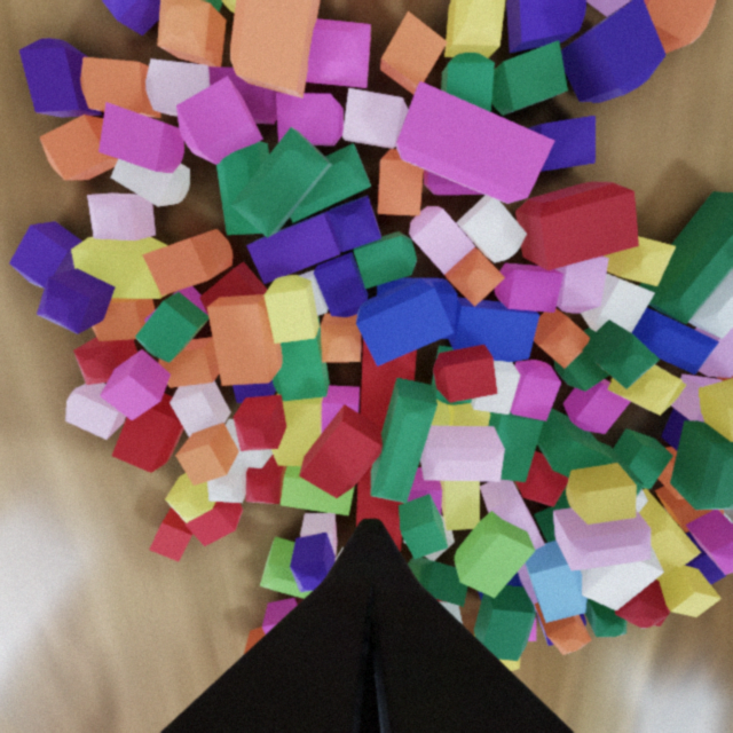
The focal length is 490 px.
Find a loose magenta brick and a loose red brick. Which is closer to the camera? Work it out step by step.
Loose magenta brick: pixel (481, 144), depth ≈ 8.2 cm
Loose red brick: pixel (322, 469), depth ≈ 10.3 cm
Compare the depths: 8.2 < 10.3
Closer to the camera: loose magenta brick
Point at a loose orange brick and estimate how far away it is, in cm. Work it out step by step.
Pixel: (209, 443)
Edge pixels: (183, 468), (233, 441)
Size in the image = √((233 - 183)² + (468 - 441)²) = 57 px
Physical size ≈ 1.2 cm
Depth = focal length × physical size / size in the image = 490 × 1.2 / 57 = 10.3 cm
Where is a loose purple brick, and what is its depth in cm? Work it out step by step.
Pixel: (594, 63)
Edge pixels: (571, 86), (656, 29)
Size in the image = √((656 - 571)² + (86 - 29)²) = 102 px
Physical size ≈ 1.7 cm
Depth = focal length × physical size / size in the image = 490 × 1.7 / 102 = 8.2 cm
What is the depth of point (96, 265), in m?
0.098
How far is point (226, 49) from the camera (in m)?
0.092
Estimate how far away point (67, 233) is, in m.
0.102
